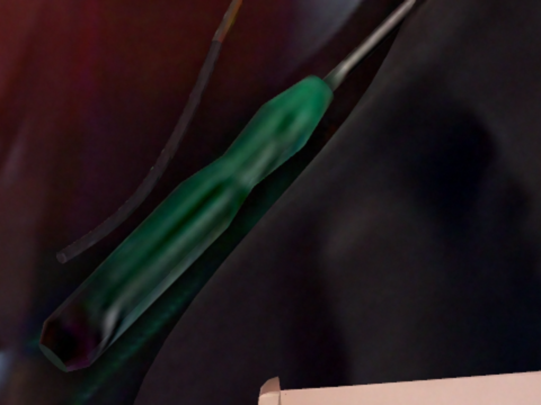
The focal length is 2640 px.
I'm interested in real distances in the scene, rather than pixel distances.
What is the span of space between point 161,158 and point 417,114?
0.055 metres

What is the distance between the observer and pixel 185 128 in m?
0.551

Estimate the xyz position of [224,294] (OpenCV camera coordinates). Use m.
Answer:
(-0.009, 0.018, 0.525)

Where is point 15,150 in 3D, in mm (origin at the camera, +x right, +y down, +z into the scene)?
(-54, -11, 557)

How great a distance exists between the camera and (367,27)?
570mm

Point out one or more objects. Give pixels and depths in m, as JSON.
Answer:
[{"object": "thin wire", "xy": [231, 11], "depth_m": 0.569}, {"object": "green screwdriver", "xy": [148, 246], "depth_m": 0.535}]

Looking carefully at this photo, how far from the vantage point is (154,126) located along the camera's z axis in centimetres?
56.0

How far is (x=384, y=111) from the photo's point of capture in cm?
53.2

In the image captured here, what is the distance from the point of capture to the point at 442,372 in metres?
0.499

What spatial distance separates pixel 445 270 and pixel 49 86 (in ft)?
0.347

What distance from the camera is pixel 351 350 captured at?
1.653 feet

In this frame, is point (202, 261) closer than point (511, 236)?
No

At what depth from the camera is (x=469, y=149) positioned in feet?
1.697

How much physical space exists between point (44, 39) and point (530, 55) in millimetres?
108

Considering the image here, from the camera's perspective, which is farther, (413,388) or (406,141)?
(406,141)

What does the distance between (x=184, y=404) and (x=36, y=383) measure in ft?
0.121

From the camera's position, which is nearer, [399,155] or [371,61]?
[399,155]

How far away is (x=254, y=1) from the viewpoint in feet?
1.877
